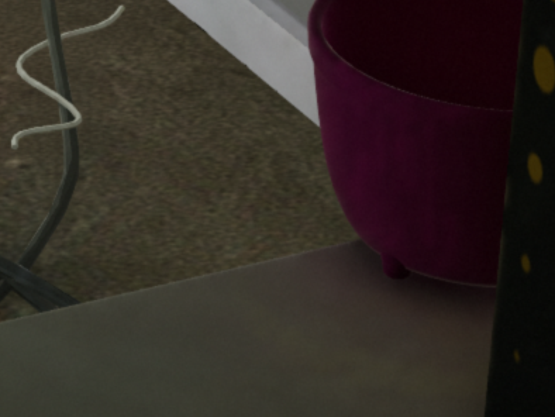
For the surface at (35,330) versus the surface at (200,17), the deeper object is the surface at (200,17).
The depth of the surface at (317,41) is 0.53 metres.
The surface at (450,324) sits 0.53 metres from the camera.
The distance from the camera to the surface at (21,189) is 2.01 metres.
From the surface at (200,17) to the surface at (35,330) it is 1.69 metres.
